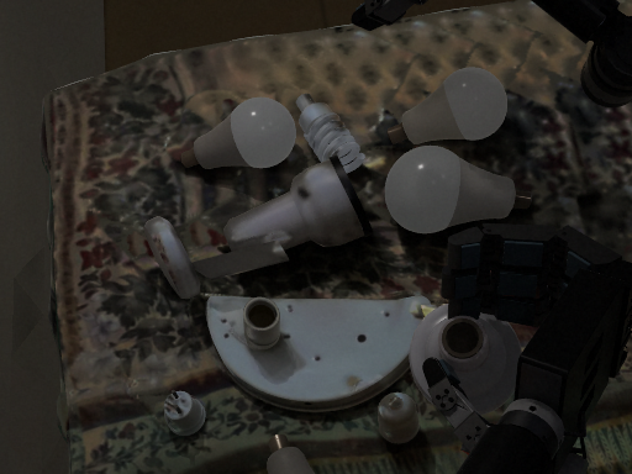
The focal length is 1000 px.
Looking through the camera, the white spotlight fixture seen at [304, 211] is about 1141 mm away.
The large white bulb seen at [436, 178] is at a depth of 1118 mm.
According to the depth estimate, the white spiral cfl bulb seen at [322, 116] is 1242 mm from the camera.
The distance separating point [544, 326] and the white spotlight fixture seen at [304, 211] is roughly 496 mm.
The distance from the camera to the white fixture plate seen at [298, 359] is 1109 mm.
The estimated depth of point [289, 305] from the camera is 1144 mm.
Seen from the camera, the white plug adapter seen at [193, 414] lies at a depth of 1085 mm.
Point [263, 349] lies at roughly 1114 mm from the camera.
